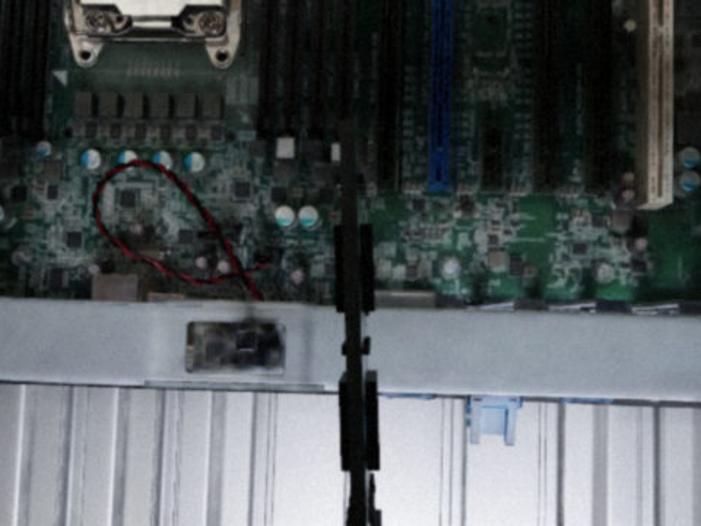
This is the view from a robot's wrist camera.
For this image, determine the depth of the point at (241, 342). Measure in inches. Looks like 6.0 in.
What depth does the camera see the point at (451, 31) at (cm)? It's about 30.2 cm away.
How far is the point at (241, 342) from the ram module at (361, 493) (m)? Looks like 0.091 m.
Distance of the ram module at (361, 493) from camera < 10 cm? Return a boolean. True
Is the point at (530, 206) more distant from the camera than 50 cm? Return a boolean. False
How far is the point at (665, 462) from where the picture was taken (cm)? Close to 31.5 cm.
